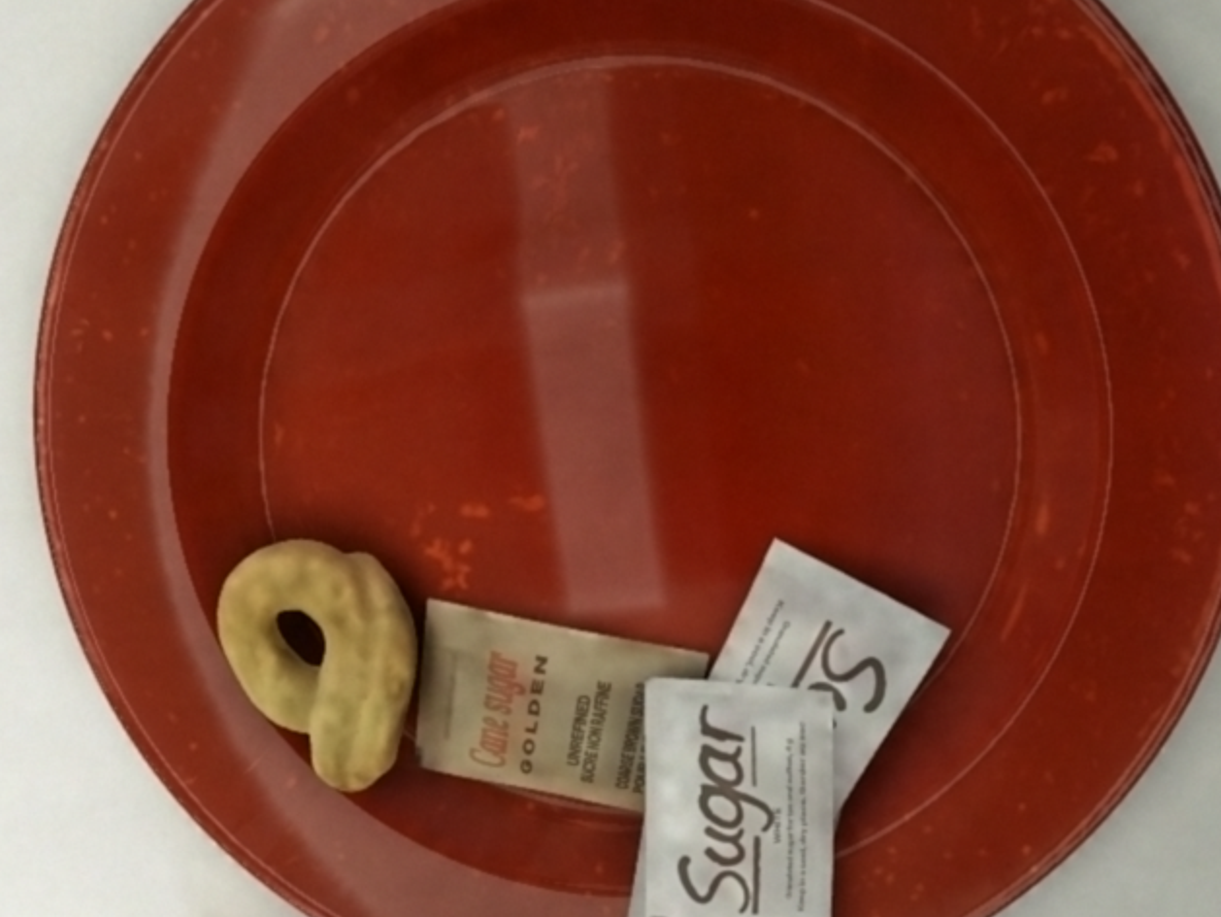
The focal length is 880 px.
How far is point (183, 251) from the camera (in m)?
0.144
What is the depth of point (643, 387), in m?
0.169
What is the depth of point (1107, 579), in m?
0.169
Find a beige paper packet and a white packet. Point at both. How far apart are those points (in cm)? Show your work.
Beige paper packet: pixel (532, 673), depth ≈ 18.3 cm
White packet: pixel (754, 838), depth ≈ 18.1 cm
Gap in the image plane ≈ 5.9 cm
Depth gap = 18.3 - 18.1 = 0.2 cm
Straight-line distance = √(gap in the image plane² + depth gap²) = √(5.9² + 0.2²) = 5.9 cm
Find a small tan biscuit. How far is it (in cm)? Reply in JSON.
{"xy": [344, 692], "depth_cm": 16.3}
